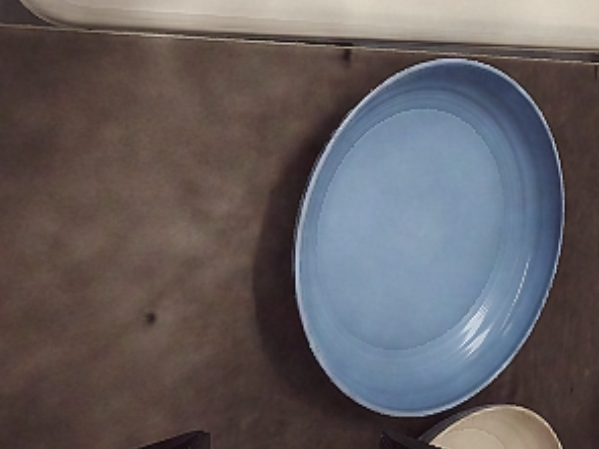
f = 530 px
From the camera, how far is the spot at pixel (345, 189)?
A: 589 millimetres
B: 1237 millimetres
C: 134 millimetres
D: 281 millimetres
D

how far is the spot at pixel (421, 304) from the blue plate near (379, 251) in real life
A: 29 millimetres
B: 50 millimetres
B

distance from camera to the blue plate near (379, 251)?
A: 301 millimetres
B: 147 millimetres
A

In this picture, how far from the camera is the spot at pixel (154, 427)?
A: 523 millimetres
B: 1057 millimetres
C: 259 millimetres
C

Is the spot at pixel (231, 407) farther from the camera than the spot at pixel (421, 304), or is it the other way around?
A: the spot at pixel (421, 304)
B: the spot at pixel (231, 407)
A

